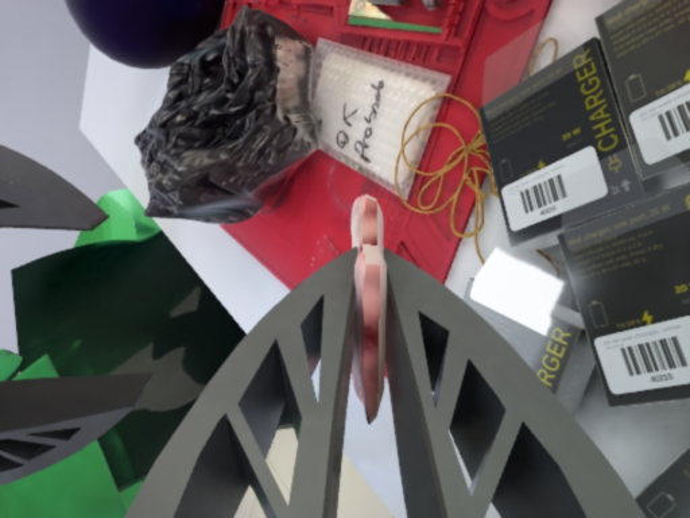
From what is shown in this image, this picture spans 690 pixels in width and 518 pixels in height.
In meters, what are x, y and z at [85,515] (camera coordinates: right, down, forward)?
(-0.319, 0.316, 0.611)

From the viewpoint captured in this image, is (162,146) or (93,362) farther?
(93,362)

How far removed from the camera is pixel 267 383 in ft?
0.25

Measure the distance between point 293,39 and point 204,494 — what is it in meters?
0.46

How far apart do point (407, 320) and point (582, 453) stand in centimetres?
3.0

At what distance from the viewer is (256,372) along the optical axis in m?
0.07

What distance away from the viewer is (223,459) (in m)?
0.07

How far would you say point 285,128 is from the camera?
439 millimetres

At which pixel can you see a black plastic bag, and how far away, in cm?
(198, 169), 42.9 cm

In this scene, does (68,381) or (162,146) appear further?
(162,146)

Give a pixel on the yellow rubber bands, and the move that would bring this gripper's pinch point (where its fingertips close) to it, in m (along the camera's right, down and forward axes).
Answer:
(472, 185), offset (0.083, -0.056, 0.238)

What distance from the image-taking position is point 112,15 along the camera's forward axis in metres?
0.62

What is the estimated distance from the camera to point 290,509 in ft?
0.18

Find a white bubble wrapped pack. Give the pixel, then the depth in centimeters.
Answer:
(348, 109), 43.9 centimeters

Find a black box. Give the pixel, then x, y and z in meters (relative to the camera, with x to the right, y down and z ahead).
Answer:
(547,91), at (0.111, -0.092, 0.272)

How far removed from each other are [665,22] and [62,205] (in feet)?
0.85

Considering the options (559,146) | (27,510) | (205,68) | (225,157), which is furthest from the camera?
(27,510)

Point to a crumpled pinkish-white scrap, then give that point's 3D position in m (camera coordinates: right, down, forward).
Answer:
(373, 382), at (0.005, 0.020, 0.080)

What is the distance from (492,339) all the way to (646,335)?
0.638ft

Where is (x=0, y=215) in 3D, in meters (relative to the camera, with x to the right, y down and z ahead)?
(-0.086, -0.011, 0.125)

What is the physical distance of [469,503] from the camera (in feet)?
0.18

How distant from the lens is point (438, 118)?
0.37 m
